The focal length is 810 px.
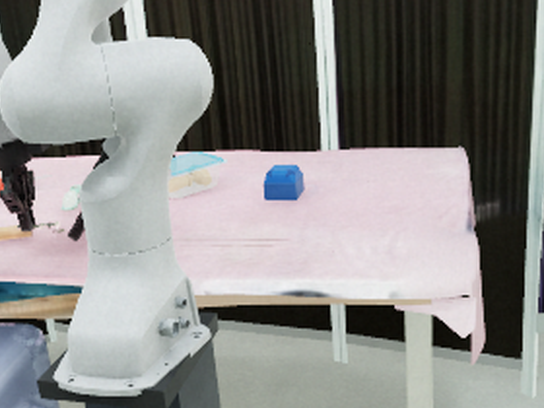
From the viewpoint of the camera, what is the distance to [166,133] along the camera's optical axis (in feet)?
3.143

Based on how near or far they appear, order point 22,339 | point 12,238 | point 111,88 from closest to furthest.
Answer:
1. point 111,88
2. point 22,339
3. point 12,238

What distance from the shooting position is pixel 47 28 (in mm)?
918

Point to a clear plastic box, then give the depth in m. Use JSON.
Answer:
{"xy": [189, 181], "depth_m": 1.678}

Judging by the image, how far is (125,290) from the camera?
978 mm

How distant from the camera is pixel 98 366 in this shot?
37.52 inches

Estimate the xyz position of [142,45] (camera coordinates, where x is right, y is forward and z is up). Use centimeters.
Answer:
(-15.2, 94.7, 18.5)

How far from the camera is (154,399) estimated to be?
3.069 feet

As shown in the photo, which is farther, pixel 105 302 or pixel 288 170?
pixel 288 170

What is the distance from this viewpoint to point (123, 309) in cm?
96.4

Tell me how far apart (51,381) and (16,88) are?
35.6 centimetres

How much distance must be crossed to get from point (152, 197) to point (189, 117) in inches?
4.19

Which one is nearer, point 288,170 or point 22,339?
point 22,339

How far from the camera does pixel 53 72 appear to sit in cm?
90.6

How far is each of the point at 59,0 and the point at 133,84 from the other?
126mm

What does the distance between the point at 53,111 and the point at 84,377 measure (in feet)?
1.058

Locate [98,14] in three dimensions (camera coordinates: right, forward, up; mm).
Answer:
(-204, 945, 222)

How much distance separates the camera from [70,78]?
0.910 metres
